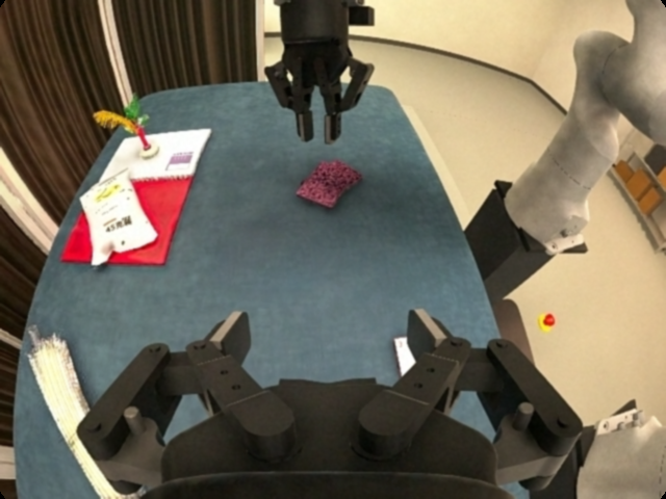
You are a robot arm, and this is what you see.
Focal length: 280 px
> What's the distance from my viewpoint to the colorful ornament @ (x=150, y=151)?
44 cm.
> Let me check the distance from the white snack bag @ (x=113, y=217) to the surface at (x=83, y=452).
33 cm.
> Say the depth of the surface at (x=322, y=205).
41 cm.
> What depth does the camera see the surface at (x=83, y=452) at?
16 cm.
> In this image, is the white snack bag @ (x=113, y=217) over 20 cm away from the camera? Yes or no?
Yes.
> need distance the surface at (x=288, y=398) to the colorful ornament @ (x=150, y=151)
55 cm.
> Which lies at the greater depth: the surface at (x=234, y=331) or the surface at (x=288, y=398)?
The surface at (x=234, y=331).
